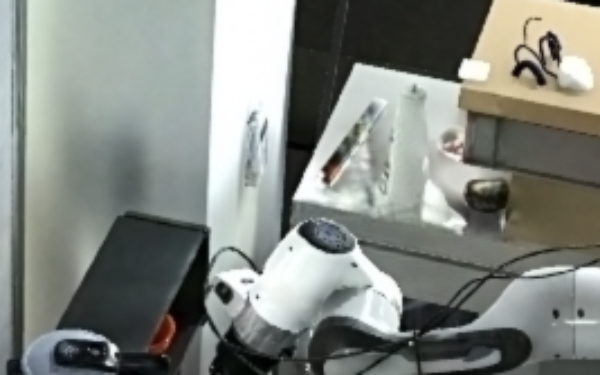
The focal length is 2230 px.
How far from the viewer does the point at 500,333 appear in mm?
2612

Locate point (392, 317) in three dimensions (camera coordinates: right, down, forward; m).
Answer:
(0.111, 0.156, 2.678)

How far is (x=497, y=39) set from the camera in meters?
3.662

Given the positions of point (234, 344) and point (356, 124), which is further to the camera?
point (356, 124)

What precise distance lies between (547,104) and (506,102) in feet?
0.211

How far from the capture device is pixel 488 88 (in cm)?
353.7

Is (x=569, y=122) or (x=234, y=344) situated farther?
(x=569, y=122)

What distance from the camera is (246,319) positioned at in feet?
8.949

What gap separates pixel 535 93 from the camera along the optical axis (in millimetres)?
3535

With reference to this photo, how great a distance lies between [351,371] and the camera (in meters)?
2.621

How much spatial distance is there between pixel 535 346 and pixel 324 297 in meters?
0.263

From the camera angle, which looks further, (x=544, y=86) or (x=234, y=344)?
(x=544, y=86)

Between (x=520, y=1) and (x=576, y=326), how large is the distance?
1239mm

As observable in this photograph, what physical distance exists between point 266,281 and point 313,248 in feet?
0.281

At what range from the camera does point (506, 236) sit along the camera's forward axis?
367.6 cm

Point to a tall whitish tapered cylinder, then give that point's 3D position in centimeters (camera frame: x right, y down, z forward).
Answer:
[412, 122], at (18.4, -10.7, 365.7)

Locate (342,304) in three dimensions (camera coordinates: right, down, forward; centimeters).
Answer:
(5.1, 14.0, 266.5)

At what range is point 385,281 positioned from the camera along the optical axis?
271.4 centimetres
